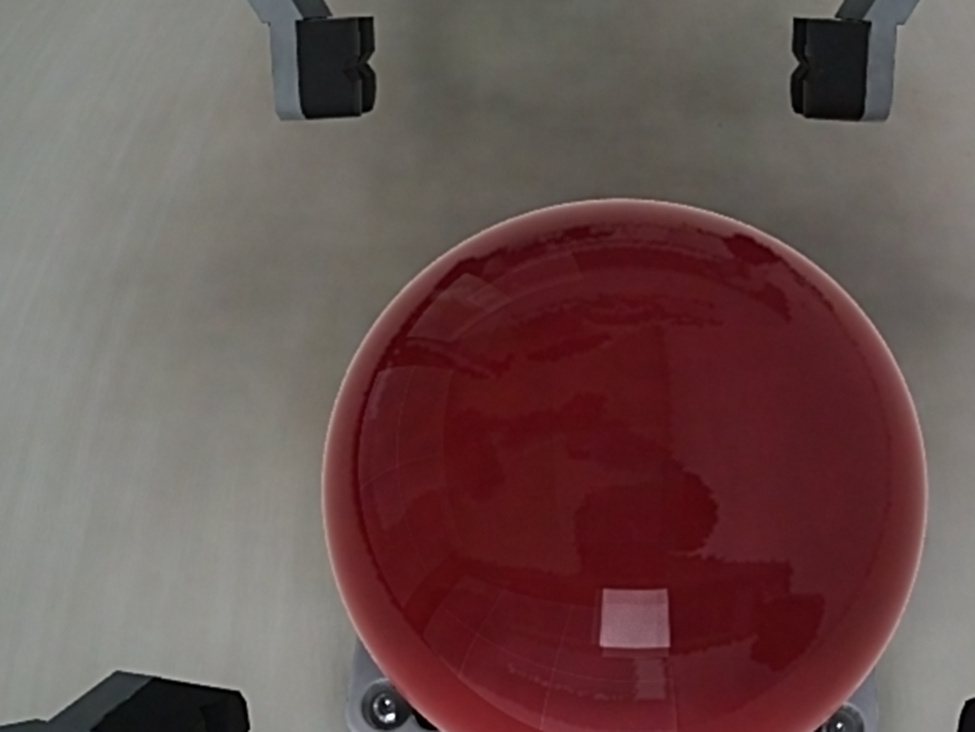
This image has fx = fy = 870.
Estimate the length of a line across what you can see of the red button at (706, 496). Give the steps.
Actual size ≈ 7.8 cm
Endpoints: (321, 496), (926, 496)
Size in the image = 926 - 321 = 605 px
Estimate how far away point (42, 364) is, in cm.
18.3
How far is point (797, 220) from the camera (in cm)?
20.8
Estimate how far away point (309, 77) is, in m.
0.140
